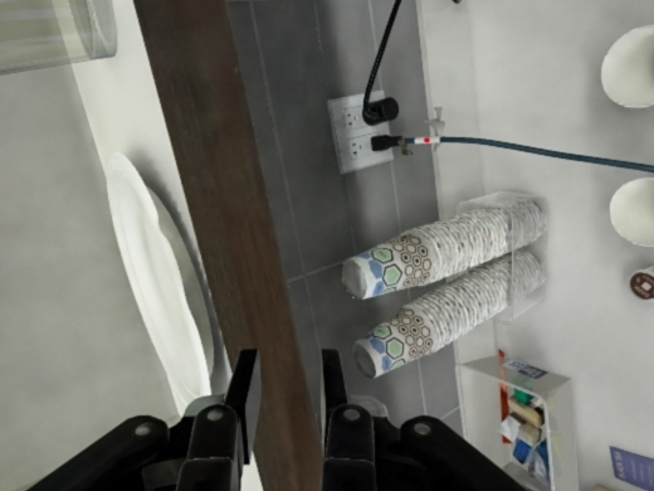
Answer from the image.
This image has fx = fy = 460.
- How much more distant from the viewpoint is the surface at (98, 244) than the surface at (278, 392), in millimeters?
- 198mm
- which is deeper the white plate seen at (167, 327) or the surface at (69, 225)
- the surface at (69, 225)
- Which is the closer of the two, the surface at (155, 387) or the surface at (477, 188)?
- the surface at (155, 387)
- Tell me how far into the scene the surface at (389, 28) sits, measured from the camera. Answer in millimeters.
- 631mm
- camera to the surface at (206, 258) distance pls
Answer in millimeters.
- 298mm
